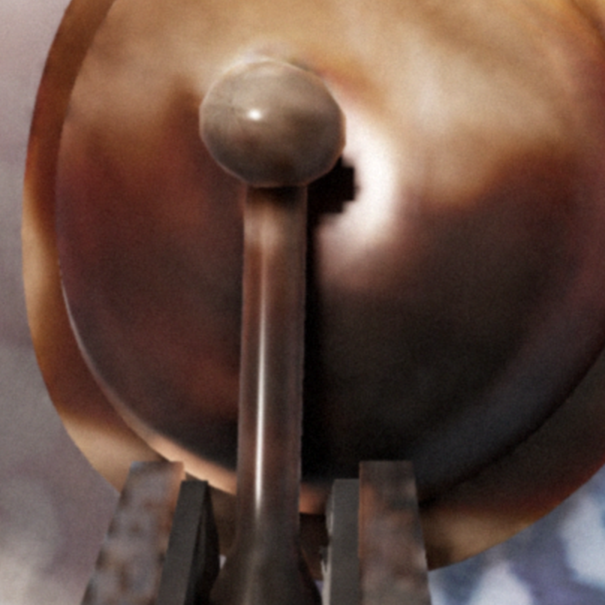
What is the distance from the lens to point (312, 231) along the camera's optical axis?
9.1 cm

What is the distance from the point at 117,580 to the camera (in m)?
0.077

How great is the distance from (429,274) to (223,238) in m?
0.018

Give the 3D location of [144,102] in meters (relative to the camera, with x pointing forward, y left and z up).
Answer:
(0.098, 0.013, 0.017)

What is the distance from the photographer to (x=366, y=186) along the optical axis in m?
0.089

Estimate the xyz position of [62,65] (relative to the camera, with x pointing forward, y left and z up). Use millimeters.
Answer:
(115, 24, 24)

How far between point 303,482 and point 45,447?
0.104m

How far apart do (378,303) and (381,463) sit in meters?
0.013

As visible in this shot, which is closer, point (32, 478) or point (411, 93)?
point (411, 93)

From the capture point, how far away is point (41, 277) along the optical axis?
0.379 feet

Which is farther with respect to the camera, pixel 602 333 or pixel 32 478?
pixel 32 478

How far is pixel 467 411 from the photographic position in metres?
0.090

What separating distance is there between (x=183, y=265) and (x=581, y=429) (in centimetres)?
3.6

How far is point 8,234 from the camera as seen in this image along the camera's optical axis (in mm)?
185

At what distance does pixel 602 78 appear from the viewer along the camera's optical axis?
92mm

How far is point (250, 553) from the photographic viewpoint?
81 millimetres

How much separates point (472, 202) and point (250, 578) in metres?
0.033

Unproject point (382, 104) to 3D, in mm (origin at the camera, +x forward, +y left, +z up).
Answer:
(89, -6, 16)

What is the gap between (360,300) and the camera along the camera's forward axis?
3.52 inches

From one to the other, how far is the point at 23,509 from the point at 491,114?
13.1 centimetres
